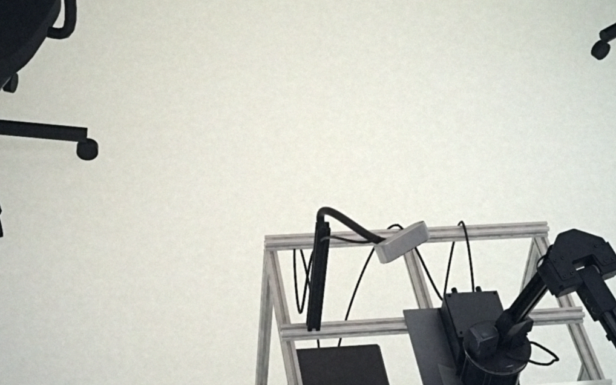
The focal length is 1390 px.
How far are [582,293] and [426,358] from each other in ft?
1.345

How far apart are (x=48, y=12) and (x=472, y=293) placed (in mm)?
1494

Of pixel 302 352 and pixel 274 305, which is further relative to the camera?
pixel 302 352

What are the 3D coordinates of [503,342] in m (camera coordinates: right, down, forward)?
(0.289, 0.222, 2.047)

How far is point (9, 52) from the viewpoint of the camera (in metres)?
3.129

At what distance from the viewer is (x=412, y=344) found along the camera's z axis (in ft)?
7.164

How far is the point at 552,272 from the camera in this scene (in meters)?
1.792

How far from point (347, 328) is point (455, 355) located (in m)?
0.184

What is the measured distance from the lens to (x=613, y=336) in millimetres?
1784

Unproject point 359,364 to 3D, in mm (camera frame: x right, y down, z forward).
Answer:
(93, 308, 2493)

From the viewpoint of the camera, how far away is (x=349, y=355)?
250.6cm

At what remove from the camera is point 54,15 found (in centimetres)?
331.4

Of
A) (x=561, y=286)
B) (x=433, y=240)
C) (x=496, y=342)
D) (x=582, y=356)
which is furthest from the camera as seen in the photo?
(x=433, y=240)

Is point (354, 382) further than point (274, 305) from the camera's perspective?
Yes

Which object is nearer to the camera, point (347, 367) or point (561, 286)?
point (561, 286)

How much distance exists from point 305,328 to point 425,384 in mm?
219

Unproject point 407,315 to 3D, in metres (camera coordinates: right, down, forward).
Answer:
(0.160, 0.198, 2.230)

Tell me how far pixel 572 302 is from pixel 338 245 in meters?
0.405

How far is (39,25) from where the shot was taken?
126.69 inches

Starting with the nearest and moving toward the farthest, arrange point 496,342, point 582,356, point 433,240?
point 496,342, point 582,356, point 433,240

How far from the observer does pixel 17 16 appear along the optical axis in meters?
3.242

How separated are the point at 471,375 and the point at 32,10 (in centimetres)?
163.9

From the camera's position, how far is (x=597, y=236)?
1.836 metres
